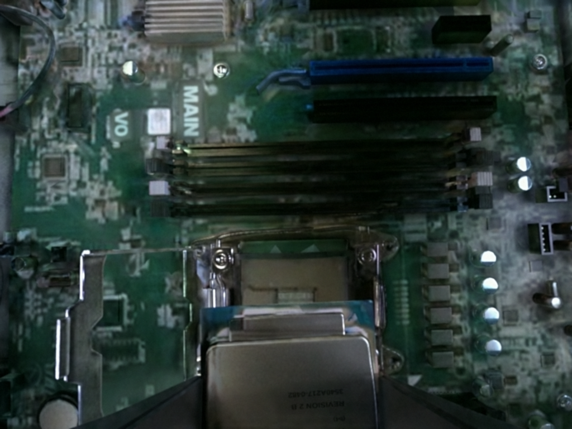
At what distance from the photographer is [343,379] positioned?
8.6cm

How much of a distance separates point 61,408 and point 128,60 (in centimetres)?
17.5

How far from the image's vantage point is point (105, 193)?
179 mm

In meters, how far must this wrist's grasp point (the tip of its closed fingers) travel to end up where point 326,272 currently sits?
0.083

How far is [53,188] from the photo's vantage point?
17.9 centimetres

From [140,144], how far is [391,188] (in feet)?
0.424

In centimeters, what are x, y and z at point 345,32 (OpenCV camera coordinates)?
(3.1, -9.6, 18.4)

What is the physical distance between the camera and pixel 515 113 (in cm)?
18.0

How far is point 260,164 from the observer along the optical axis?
0.172m

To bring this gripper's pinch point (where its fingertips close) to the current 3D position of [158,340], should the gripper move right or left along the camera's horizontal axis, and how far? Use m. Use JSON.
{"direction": "left", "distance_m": 0.064}

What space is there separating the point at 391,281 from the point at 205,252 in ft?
0.307

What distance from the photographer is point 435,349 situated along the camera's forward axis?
0.169m

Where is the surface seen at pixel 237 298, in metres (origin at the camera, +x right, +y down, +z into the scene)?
(-0.024, 0.041, 0.170)

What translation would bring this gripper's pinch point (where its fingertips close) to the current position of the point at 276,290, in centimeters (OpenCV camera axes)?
(-0.5, -0.9, 7.9)

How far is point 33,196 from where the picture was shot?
179 millimetres

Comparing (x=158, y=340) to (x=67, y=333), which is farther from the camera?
(x=158, y=340)

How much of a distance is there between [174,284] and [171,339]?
0.089 feet

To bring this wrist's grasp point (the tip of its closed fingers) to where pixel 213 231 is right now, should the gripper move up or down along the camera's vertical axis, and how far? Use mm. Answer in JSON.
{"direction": "up", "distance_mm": 38}

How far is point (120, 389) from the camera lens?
17.2cm

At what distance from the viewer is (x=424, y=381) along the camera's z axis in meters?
0.171

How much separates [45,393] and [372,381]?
0.171m

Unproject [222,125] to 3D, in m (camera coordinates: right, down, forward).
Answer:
(-0.033, -0.046, 0.180)

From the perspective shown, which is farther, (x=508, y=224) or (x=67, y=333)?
(x=508, y=224)

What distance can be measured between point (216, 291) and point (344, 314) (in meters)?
0.093
